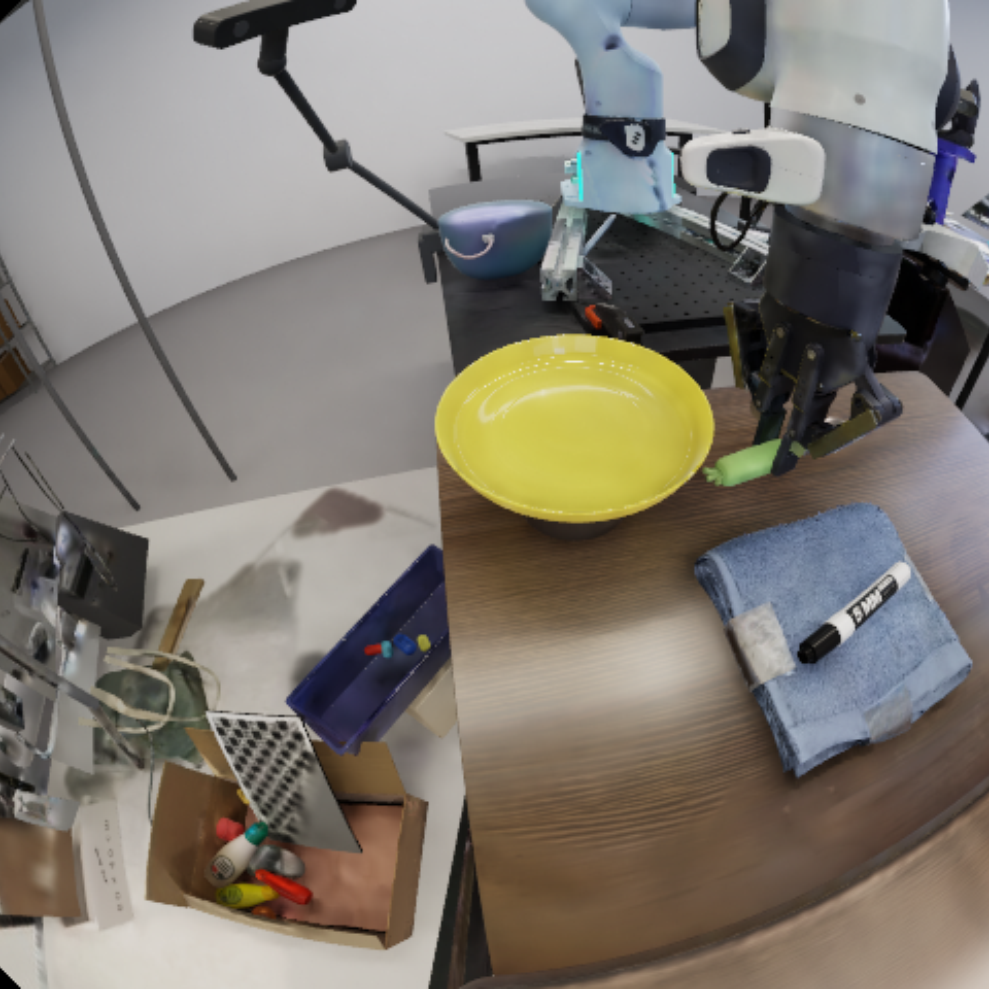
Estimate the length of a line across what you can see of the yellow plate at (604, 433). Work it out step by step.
True size: about 18.4 cm
Opposite edges: (434, 429), (712, 429)
Size in pixels = 712 - 434 = 278 px
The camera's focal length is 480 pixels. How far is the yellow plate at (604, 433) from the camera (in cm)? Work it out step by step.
Depth = focal length * true size / size in pixels = 480 * 18.4 / 278 = 31.8 cm
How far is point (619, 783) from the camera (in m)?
0.232
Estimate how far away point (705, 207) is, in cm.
83.2
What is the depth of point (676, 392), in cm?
33.3
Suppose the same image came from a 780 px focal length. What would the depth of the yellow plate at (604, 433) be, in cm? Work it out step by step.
Depth = focal length * true size / size in pixels = 780 * 18.4 / 278 = 51.6 cm
